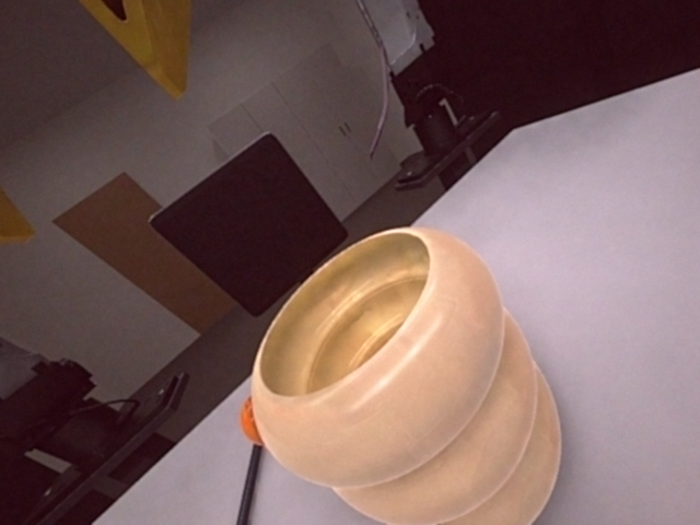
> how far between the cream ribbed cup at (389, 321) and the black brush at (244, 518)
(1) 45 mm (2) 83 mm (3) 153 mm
3
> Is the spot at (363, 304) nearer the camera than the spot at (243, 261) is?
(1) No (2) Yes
2
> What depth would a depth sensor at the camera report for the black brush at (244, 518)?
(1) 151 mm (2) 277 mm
1
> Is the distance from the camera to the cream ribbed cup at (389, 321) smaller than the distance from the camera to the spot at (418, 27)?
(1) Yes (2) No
1
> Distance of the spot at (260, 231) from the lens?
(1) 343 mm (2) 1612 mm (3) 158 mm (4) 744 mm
4
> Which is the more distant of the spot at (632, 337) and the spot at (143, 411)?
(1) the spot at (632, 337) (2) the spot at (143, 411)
2
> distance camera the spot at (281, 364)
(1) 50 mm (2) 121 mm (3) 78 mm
2
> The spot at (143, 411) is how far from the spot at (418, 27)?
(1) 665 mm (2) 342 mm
1
